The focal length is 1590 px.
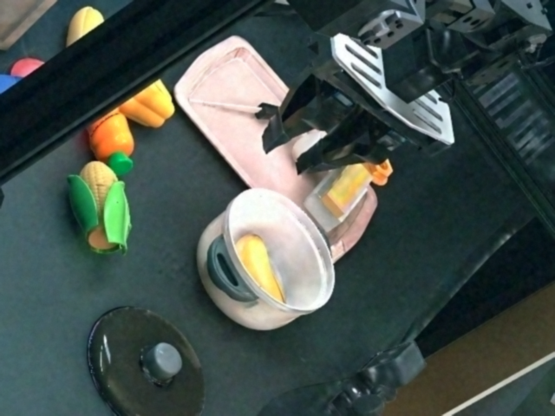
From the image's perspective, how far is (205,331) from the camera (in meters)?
1.300

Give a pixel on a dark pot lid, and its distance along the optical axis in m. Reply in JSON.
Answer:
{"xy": [142, 340], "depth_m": 1.229}

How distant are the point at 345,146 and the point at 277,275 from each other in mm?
177

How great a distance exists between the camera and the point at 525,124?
184.5cm

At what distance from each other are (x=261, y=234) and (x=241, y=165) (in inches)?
3.13

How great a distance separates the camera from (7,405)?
1123 millimetres

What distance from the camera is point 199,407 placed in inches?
48.75

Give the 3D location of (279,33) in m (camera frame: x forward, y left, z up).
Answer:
(1.593, -0.002, 0.175)

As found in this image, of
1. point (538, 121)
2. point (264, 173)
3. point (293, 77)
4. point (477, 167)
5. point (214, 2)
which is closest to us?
point (214, 2)

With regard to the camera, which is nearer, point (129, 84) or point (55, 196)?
point (129, 84)

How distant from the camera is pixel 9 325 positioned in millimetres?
1162

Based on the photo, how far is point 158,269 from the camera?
1299 millimetres

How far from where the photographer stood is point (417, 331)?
1.500 m

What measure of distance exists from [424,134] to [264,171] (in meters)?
0.239

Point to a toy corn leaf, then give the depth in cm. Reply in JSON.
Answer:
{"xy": [83, 216], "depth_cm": 123.9}

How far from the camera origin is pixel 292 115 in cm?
122.5

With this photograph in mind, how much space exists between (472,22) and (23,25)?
40.5cm

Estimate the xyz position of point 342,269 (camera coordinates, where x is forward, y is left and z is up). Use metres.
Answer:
(1.467, -0.060, -0.057)

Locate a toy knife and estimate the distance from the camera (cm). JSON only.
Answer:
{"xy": [263, 109], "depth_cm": 147.9}

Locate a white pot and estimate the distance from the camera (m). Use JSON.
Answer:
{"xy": [302, 278], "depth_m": 1.379}

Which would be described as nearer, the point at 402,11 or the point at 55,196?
the point at 402,11
